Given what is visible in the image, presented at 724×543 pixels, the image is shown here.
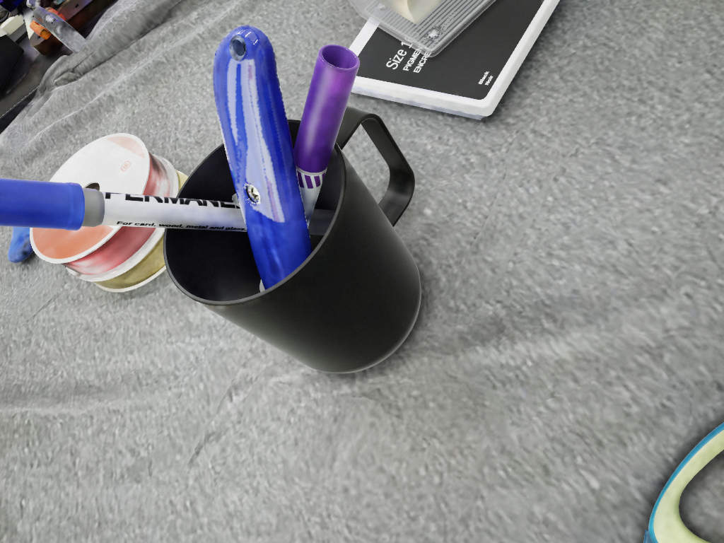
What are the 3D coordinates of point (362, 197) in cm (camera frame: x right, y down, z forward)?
(0.0, -2.9, 22.2)

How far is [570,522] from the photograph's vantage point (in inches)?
8.86

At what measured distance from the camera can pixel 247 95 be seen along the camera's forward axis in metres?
0.193

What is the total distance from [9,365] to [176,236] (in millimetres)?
252

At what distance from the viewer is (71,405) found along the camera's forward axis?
36.3cm

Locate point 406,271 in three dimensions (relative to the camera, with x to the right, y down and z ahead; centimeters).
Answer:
(2.1, 0.0, 26.3)

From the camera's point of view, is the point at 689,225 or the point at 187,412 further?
the point at 187,412

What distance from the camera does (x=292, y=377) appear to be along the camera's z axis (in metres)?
0.305

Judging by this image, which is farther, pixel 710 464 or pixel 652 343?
pixel 652 343

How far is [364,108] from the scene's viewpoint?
1.224 ft

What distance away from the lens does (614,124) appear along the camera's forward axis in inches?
11.54

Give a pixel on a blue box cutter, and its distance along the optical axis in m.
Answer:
(281, 234), 0.220 m

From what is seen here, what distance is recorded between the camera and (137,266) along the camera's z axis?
0.369m

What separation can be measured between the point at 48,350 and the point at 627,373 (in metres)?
0.363

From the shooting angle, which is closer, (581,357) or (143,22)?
(581,357)

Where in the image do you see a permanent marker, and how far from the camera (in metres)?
(102, 206), 0.208 metres

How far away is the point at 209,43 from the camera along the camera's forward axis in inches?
18.85

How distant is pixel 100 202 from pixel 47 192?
17mm

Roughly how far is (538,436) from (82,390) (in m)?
0.281
